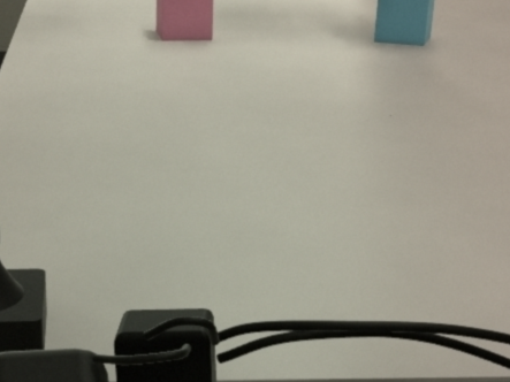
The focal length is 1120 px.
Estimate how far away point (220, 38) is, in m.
1.35
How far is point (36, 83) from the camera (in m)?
1.11
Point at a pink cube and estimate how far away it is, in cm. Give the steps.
Position in the image: (176, 1)
Endpoints: (156, 11), (212, 11)
Apparent size = 212 - 156 = 56 px
Physical size: about 6.9 cm
Depth = focal length * physical size / apparent size = 1120 * 6.9 / 56 = 138.0 cm
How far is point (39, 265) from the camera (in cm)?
67.2
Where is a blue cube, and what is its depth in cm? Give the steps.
Position in the image: (412, 10)
Endpoints: (376, 12), (432, 17)
Apparent size = sqrt((432 - 376)^2 + (17 - 12)^2) = 56 px
Physical size: about 7.0 cm
Depth = focal length * physical size / apparent size = 1120 * 7.0 / 56 = 140.0 cm
